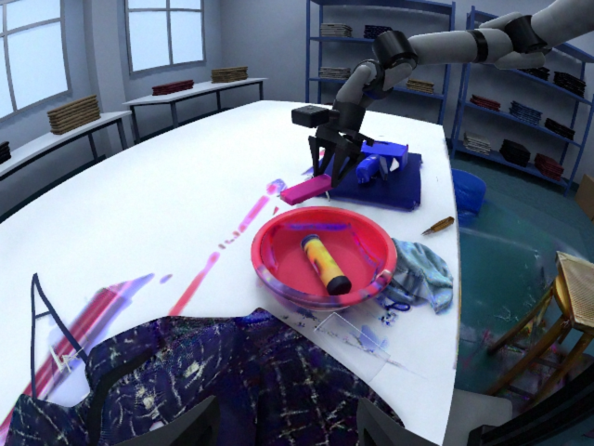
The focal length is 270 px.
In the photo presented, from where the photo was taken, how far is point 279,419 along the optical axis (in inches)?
7.44

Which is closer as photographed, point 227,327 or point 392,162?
point 227,327

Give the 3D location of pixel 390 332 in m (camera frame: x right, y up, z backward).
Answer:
(0.108, -0.126, -0.277)

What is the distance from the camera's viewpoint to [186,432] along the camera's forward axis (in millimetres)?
65

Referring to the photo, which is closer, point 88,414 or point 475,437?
point 88,414

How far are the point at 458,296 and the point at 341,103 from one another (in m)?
0.345

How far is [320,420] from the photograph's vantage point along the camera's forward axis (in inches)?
7.43

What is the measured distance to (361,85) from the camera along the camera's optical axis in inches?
14.54

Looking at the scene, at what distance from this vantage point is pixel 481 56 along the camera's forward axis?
313mm

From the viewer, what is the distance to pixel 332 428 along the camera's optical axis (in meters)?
0.182

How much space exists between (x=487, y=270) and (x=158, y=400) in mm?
1796

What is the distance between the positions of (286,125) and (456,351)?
0.951m

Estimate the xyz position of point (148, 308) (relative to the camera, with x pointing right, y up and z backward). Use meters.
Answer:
(-0.193, -0.111, -0.298)

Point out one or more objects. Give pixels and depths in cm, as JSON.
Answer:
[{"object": "light blue rag", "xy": [435, 282], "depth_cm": 31.1}, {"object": "transparent rectangular sheet", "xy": [341, 333], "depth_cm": 27.3}, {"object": "pink rectangular block", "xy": [289, 196], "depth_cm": 41.0}, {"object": "wooden stool", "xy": [505, 382], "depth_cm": 63.0}, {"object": "yellow tube", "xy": [316, 246], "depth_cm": 35.6}]

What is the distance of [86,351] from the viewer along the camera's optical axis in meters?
0.229

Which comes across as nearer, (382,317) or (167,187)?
(382,317)

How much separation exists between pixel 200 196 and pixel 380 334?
1.433 ft

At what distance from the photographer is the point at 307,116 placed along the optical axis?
34.6 centimetres
